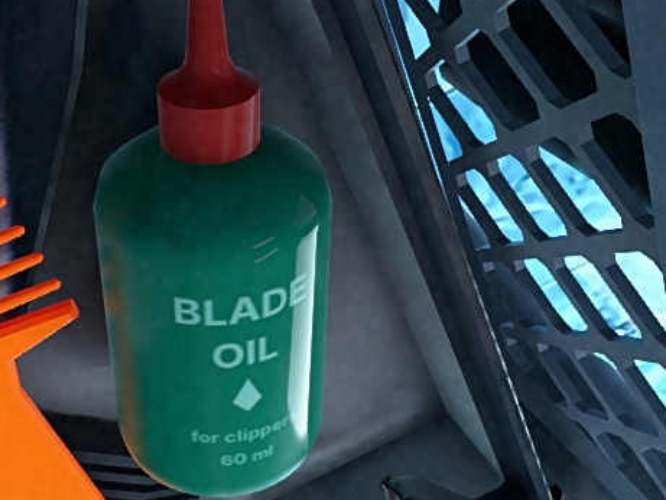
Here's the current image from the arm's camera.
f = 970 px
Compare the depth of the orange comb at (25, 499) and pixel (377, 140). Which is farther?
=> orange comb at (25, 499)
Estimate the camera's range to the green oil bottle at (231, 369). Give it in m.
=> 0.166
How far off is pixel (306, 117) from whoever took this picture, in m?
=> 0.194
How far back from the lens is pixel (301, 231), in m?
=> 0.159
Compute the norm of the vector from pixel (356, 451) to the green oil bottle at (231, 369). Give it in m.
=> 0.101
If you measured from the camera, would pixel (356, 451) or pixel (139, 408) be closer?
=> pixel (139, 408)
